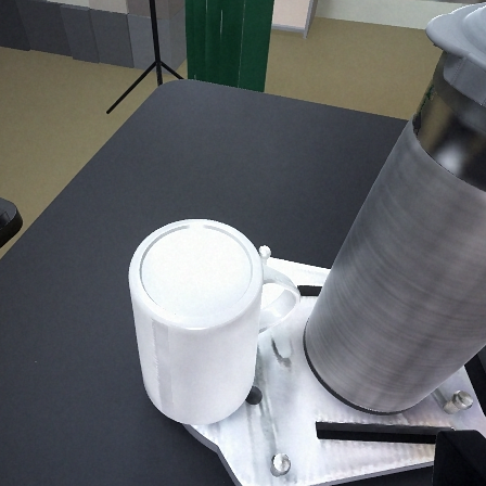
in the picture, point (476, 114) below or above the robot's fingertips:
above
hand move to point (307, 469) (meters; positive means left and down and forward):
-0.060, +0.123, +0.145
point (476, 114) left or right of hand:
right
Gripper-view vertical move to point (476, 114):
up
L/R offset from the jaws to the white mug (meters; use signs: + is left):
-0.004
